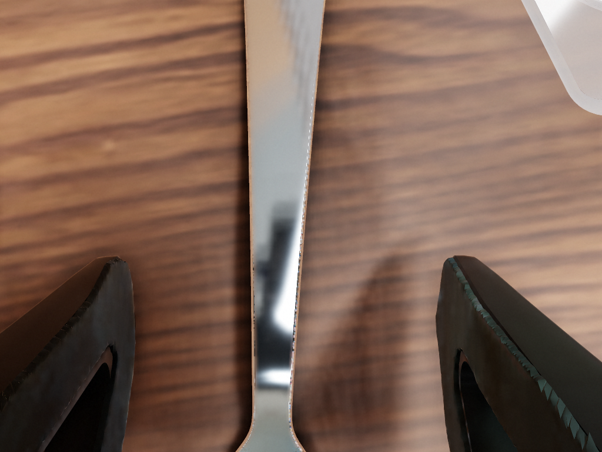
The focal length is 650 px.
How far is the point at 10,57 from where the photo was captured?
11.6cm

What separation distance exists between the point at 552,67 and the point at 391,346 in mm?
58

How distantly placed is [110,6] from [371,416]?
88mm

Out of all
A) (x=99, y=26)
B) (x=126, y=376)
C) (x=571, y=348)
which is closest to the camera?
(x=571, y=348)

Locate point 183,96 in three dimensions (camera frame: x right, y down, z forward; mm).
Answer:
(-21, -23, 117)

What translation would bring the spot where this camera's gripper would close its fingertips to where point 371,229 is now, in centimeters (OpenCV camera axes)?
(1.5, -0.9, 2.1)

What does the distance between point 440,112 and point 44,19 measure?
7.2cm

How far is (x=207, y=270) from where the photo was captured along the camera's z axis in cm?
11.9

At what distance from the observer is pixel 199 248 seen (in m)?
0.119

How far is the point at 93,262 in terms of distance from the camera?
9.1cm

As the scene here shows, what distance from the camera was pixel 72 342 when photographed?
72 mm

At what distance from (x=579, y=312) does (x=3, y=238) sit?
10.6 cm

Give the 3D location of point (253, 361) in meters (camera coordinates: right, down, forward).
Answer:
(-0.008, 0.022, 0.108)

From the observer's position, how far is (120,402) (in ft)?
0.297

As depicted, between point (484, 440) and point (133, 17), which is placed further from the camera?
point (133, 17)

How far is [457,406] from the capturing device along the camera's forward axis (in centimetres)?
8.8

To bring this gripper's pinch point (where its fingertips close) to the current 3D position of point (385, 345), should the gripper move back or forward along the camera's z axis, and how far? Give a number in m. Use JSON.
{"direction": "forward", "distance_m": 0.022}

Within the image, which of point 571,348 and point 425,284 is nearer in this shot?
point 571,348

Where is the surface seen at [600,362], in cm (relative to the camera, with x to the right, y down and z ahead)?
(3.0, 1.3, 6.5)

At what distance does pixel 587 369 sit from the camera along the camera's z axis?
2.49 inches

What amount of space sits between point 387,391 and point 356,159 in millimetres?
43

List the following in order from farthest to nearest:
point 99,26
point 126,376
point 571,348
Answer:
point 99,26 → point 126,376 → point 571,348

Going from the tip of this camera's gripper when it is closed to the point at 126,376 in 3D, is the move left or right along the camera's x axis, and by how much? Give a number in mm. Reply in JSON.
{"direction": "left", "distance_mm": 23}

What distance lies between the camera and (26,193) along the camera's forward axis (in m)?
0.118

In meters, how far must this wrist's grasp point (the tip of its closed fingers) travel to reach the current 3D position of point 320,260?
0.022

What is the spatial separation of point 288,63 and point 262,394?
56 millimetres

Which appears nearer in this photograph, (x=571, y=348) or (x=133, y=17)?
(x=571, y=348)
